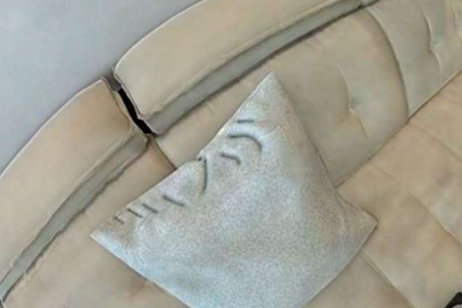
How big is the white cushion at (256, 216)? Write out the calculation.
Actual size ≈ 35.1 cm
Edge pixels: (171, 293), (322, 157)
Size in the image = √((322 - 171)² + (293 - 157)²) = 203 px
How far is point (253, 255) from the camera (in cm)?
40.7
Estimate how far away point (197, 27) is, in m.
0.44
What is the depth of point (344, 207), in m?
0.52
